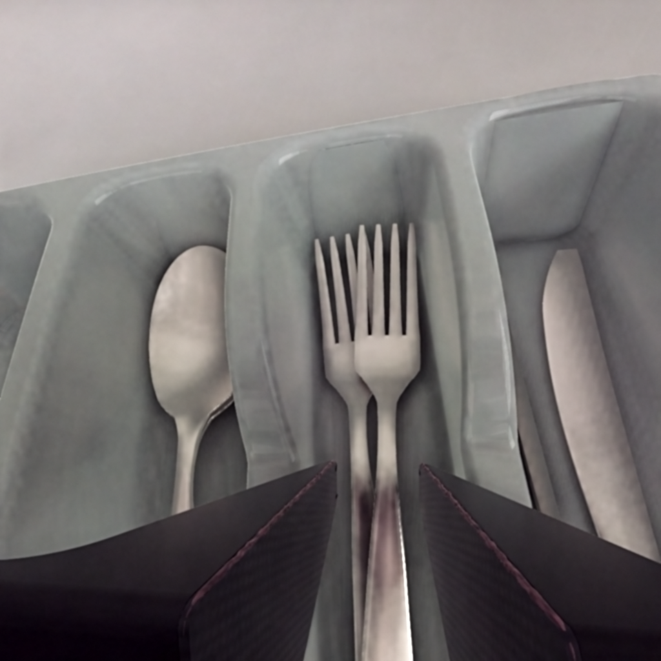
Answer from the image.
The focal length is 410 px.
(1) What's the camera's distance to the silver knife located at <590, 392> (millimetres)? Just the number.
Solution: 133
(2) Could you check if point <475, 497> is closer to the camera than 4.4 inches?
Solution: yes
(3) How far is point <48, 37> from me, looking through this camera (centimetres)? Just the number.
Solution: 31.8
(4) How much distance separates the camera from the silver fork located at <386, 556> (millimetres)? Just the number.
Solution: 108
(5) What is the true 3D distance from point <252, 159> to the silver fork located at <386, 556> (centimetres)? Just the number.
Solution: 12.5
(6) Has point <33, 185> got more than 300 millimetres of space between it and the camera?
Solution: no
